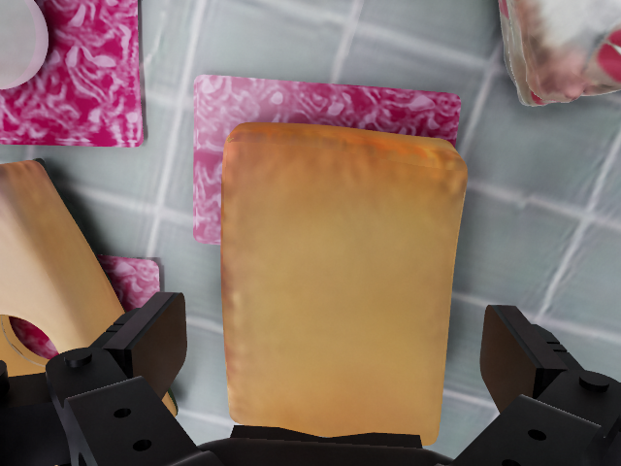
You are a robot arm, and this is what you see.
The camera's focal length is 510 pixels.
Q: How big is the gap between the gripper tips and the yellow sponge near <355, 215>, in inches? Reply in plain English.
A: approx 1.3 inches
Q: how to center the jaws on the surface at <126, 266>? left or right, up or down, how much
Report lengths in inches. Reply in plain English.
A: Just 2.9 inches left and 0.2 inches up.
Q: How far should the fingers shift up or down, in the wrist frame, to be in line with the surface at <116, 107>, in inches? Reply in plain English.
A: Nudge it 2.4 inches up.
Q: I'd like the distance from the camera to the surface at <116, 107>. Report lengths in inches. Reply in plain English.
A: Depth: 6.6 inches.
Q: how far is the surface at <60, 19> away from the gripper tips
Report lengths in inches. Reply in plain English.
A: Close to 5.0 inches.
Q: In which direction and by how much should the end effector translate sideways to align with the surface at <116, 107>, in inches? Reply in plain English.
A: Approximately 2.9 inches left.
Q: how far ahead along the gripper direction is the surface at <126, 266>
Report lengths in inches. Reply in plain English.
A: Estimated 1.2 inches.
